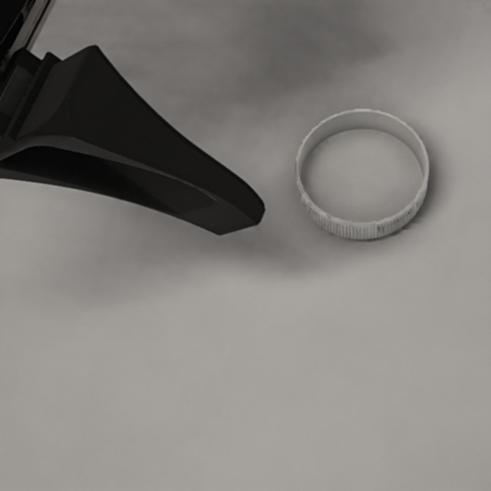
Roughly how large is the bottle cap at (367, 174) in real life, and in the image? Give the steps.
Physical span ≈ 4.0 cm
Endpoints: (295, 174), (428, 174)
Span in the image = 428 − 295 = 133 px
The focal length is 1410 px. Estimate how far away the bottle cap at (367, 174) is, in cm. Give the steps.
Distance from the camera = focal length × physical span / span in the image = 1410 × 4.0 / 133 = 42.4 cm
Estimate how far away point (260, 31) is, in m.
0.46
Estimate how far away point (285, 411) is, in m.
0.40
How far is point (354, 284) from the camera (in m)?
0.42
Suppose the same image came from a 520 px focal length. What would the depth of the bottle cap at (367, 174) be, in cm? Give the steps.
Distance from the camera = focal length × physical span / span in the image = 520 × 4.0 / 133 = 15.6 cm
